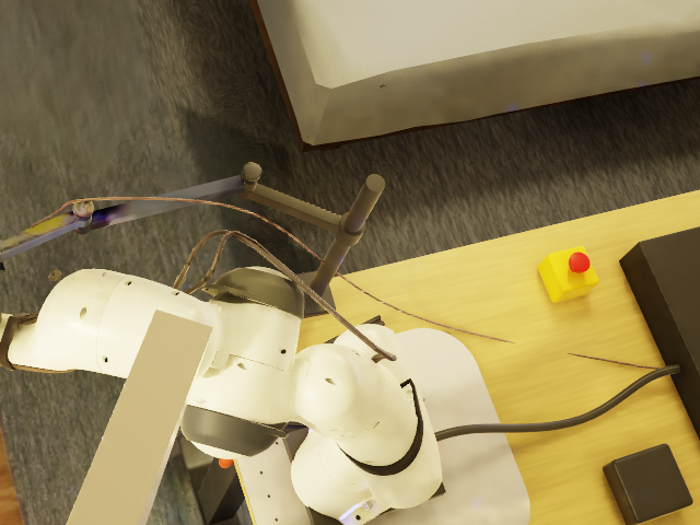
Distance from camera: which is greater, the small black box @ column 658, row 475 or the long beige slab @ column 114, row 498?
small black box
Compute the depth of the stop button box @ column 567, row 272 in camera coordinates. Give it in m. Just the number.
2.12
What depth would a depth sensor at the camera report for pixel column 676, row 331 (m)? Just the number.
2.10
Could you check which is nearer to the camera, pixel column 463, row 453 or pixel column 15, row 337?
pixel column 15, row 337
